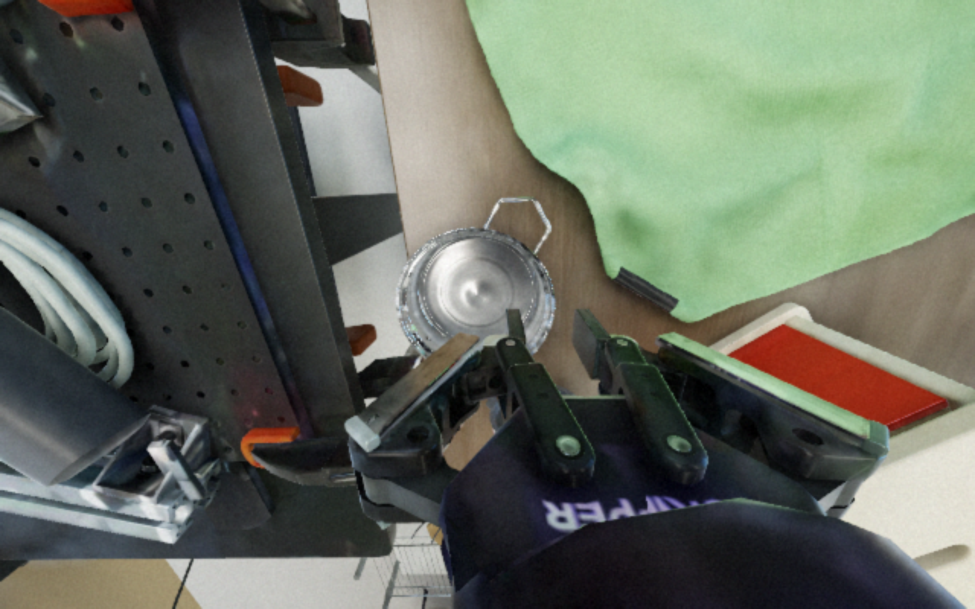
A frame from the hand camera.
What's the along-axis gap between the gripper tips and the spot at pixel column 651, row 119? -> 4.4 cm
Looking down the gripper's axis, how far ahead of the tips is the spot at pixel column 756, row 329? -> 3.8 cm
how much further forward from the fingertips to the spot at pixel column 430, row 111 -> 5.3 cm
How far do I need to slide sideways to line up with the spot at pixel column 756, row 329? -> Right 15.6 cm
Need to align with the spot at pixel column 651, row 119: what's my horizontal and vertical correction? -> Right 6.0 cm and up 10.8 cm
What vertical jog, in the gripper's frame, puts the fingertips in line with the spot at pixel column 430, row 111? -> Up 11.3 cm
